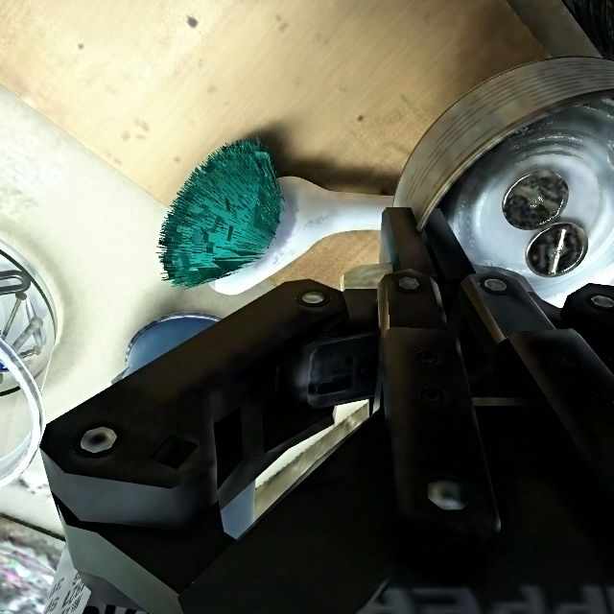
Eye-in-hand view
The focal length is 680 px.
<question>I'm trying to tell which is farther from the camera, the coin @ 530,193 or point 367,156.
A) the coin @ 530,193 B) point 367,156</question>
<answer>B</answer>
<question>What's the distance between point 59,163 and the coin @ 530,193?
A) 186 mm B) 397 mm C) 87 mm D) 848 mm</question>
<answer>A</answer>
<question>From where this photo was taken, how far away is point 17,389?
A) 1543 mm B) 326 mm C) 709 mm</question>
<answer>B</answer>
<question>Camera distance of point 369,161?
A) 458 mm B) 254 mm</question>
<answer>B</answer>
<question>Is point 414,115 at less than 320 mm from the camera?
A) Yes B) No</question>
<answer>A</answer>
<question>How distant is point 142,393 from point 369,161?
A) 91 mm B) 178 mm</question>
<answer>B</answer>
